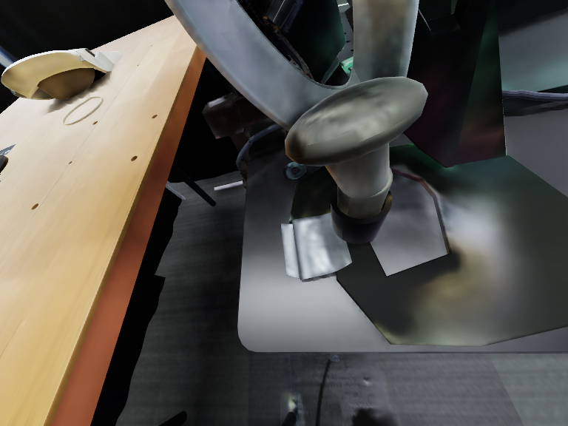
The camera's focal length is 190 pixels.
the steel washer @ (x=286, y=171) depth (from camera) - 17.1 centimetres
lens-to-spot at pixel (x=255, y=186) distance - 17.4 centimetres
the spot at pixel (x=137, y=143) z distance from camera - 23.1 centimetres
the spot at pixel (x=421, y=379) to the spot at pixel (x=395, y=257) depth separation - 55.3 centimetres
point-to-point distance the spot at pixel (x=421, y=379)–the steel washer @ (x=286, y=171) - 94.9 centimetres
